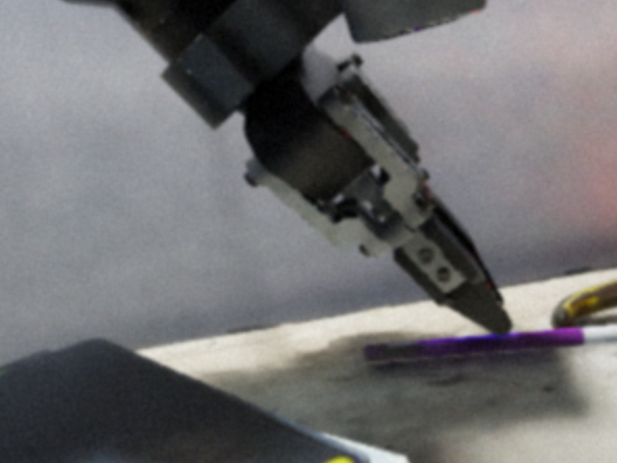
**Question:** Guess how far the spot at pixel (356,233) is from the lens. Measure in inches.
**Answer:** 8.6

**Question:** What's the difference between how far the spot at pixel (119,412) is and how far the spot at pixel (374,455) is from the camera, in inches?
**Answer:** 1.5

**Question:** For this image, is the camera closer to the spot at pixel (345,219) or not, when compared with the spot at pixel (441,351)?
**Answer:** yes

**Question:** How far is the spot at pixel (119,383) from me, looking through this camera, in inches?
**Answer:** 9.0

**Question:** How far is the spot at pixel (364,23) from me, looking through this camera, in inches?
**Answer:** 8.1

